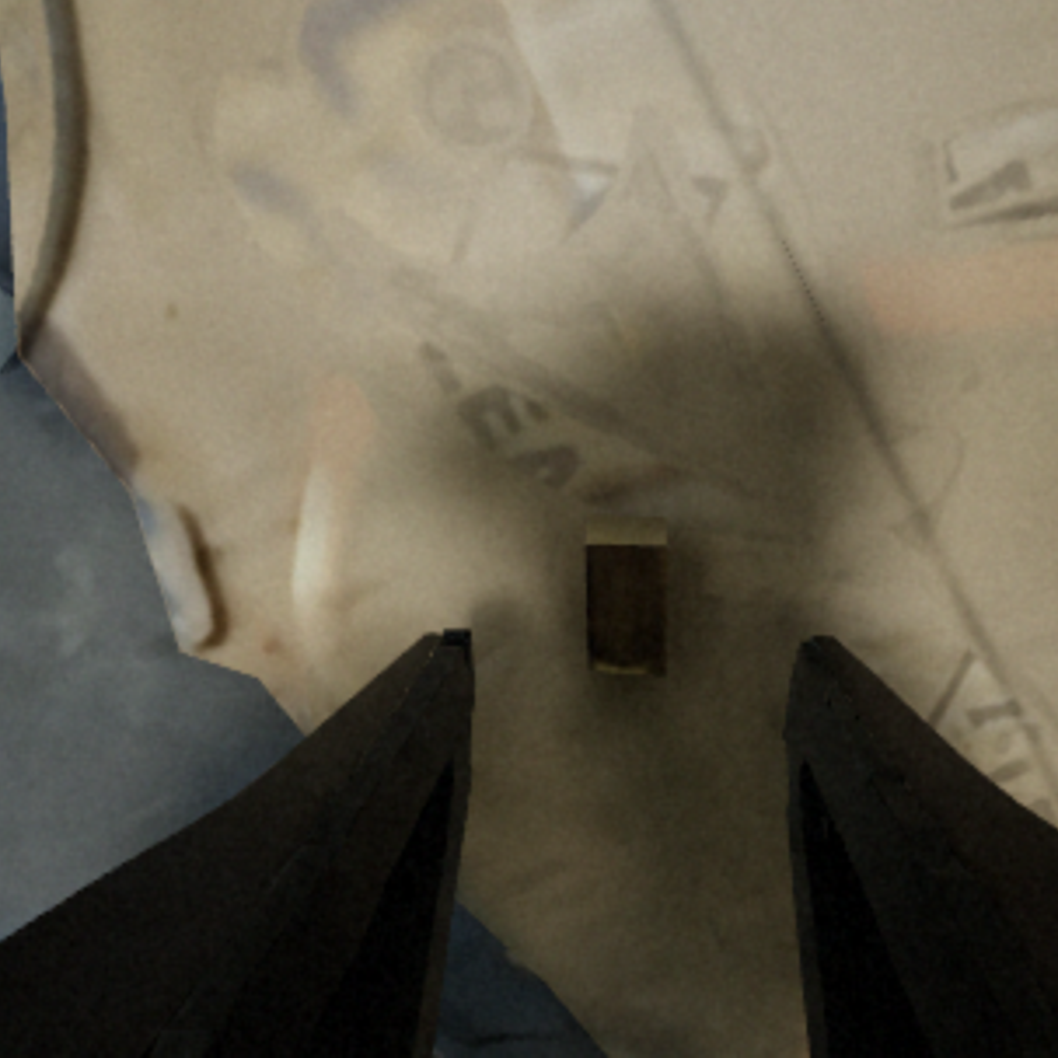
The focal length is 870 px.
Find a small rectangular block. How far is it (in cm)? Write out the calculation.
Location: (637, 616)
Edge pixels: (626, 517), (626, 673)
Size in the image = 673 − 517 = 156 px
Physical size ≈ 2.1 cm
Distance = focal length × physical size ÷ size in the image = 870 × 2.1 ÷ 156 = 11.7 cm
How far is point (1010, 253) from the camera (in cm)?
11.0
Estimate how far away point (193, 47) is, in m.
0.103
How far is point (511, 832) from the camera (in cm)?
14.1
